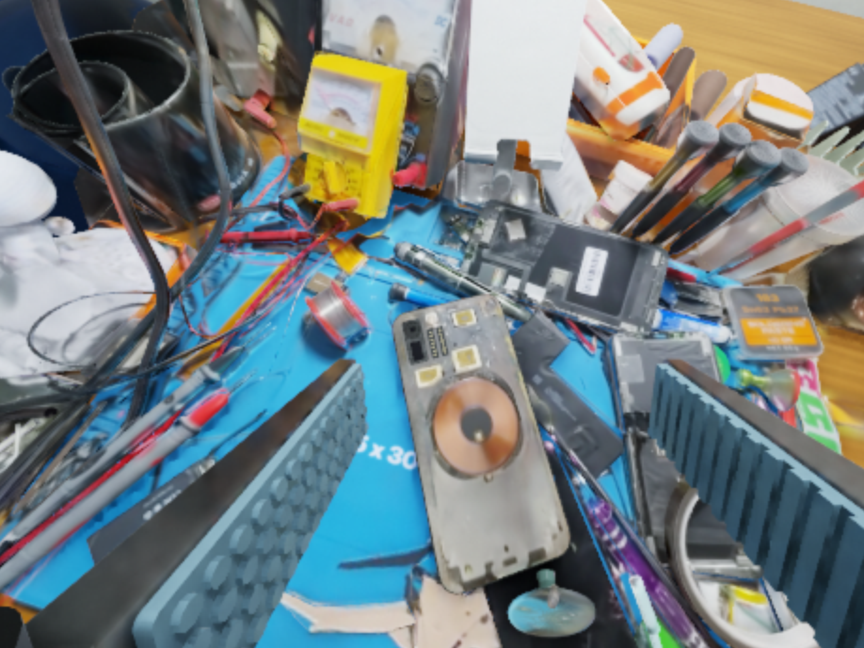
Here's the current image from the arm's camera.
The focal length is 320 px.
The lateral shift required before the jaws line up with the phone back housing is 0.018 metres left.
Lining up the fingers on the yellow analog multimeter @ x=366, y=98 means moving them 0.075 metres left and 0.122 metres up.
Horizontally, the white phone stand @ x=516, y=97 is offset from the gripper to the right.
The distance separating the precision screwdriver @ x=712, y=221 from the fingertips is 0.182 metres.
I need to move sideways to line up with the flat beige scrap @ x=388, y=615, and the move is 0.054 metres left.
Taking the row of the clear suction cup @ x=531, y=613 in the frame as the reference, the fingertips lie above it.
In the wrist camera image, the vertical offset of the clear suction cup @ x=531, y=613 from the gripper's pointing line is 0.134 metres down.
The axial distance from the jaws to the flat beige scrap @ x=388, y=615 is 0.030 metres.
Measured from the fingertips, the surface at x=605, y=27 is 0.270 metres away.
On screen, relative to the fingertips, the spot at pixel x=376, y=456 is lower.
